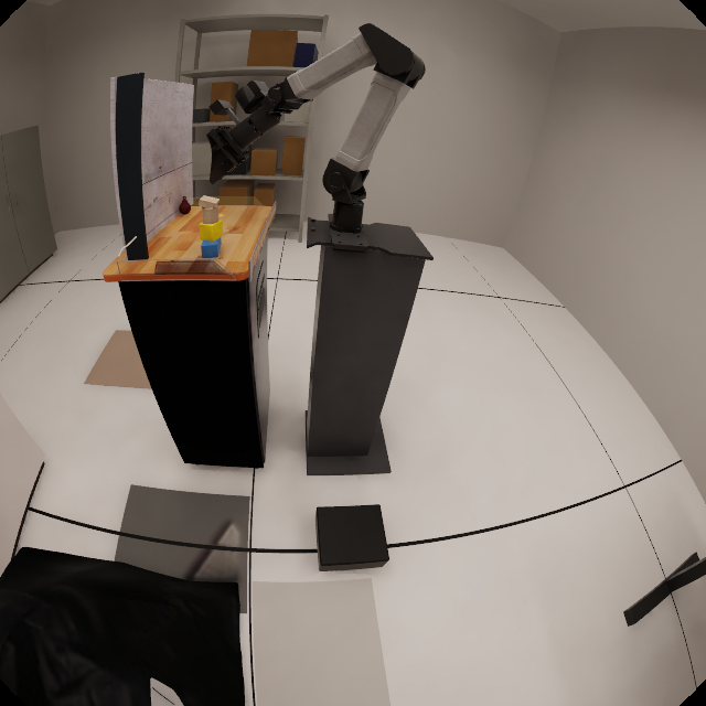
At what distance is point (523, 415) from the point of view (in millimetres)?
1390

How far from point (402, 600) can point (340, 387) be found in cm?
65.0

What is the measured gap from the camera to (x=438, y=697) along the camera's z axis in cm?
51.8

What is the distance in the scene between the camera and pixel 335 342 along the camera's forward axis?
2.553 ft

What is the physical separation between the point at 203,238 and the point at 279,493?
0.796 meters

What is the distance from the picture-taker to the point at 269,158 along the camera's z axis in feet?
6.796

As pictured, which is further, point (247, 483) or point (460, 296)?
point (460, 296)

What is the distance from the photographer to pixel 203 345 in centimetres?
65.4

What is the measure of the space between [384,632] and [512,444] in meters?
0.907

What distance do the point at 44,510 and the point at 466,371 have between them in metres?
1.904

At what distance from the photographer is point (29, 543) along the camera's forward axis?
1.913ft

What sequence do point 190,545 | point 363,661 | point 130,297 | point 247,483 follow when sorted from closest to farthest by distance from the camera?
1. point 130,297
2. point 363,661
3. point 190,545
4. point 247,483

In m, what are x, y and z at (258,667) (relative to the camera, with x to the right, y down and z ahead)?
(-0.242, 0.808, 0.551)

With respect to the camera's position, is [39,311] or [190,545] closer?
[190,545]

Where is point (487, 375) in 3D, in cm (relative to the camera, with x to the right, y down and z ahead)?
(67.5, 11.4, 157.5)

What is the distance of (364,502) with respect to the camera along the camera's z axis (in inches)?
39.30

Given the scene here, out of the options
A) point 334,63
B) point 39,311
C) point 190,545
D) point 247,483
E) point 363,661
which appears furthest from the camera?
point 39,311

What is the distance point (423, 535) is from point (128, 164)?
119.3 centimetres

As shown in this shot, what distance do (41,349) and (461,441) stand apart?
2.148m

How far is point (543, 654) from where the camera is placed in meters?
0.590

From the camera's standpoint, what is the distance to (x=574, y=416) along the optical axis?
4.666 ft

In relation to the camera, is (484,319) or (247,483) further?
(484,319)

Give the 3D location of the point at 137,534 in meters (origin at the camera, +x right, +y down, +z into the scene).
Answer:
(-0.662, 0.557, 0.759)
